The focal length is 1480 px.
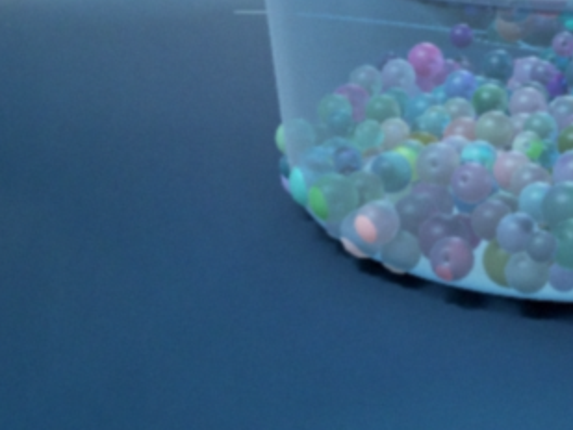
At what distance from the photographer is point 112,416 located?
0.248 m

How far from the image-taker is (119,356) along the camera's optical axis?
267mm

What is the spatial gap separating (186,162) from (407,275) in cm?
7.8

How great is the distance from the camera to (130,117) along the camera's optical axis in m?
0.372

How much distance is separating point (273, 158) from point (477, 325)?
0.302 feet

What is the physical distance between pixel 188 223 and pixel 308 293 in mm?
43

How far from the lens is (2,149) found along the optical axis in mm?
359

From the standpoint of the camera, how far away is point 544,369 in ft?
0.828

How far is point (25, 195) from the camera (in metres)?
0.335

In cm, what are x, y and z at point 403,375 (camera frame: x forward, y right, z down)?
(25.3, 2.0, 2.7)

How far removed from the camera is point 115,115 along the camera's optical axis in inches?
14.71

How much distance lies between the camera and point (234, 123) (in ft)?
1.204

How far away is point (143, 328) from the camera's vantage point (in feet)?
0.905

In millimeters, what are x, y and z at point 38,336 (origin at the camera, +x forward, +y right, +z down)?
(274, -45, 22)

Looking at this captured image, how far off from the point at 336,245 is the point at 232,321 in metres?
0.036

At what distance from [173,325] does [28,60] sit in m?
0.157

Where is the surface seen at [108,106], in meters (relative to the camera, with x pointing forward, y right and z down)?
(0.380, -0.045, -0.028)
